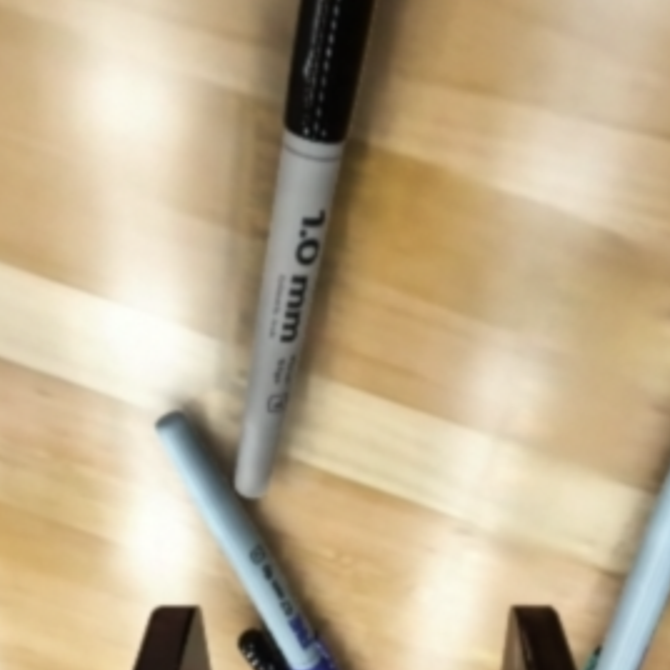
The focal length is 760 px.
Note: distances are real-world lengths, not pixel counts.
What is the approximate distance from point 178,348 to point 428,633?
108mm

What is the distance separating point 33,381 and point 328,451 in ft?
0.249

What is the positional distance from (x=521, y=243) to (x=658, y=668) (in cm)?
13.1

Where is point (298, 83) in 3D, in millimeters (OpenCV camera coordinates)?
(-6, -38, 132)

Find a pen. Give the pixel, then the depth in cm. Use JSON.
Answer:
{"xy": [263, 571], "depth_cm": 19.7}

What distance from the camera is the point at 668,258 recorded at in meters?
0.146

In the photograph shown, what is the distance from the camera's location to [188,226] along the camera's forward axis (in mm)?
164

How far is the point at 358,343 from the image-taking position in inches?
6.63

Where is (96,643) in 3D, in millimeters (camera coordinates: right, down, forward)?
(-80, 105, 243)

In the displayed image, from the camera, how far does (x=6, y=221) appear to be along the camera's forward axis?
17.2cm

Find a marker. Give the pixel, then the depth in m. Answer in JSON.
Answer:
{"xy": [311, 183], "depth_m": 0.142}

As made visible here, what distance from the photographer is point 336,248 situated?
159 mm

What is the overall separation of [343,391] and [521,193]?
0.190 feet

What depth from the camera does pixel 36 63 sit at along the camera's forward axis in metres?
0.155

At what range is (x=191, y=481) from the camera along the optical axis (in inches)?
7.27

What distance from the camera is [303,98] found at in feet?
0.436
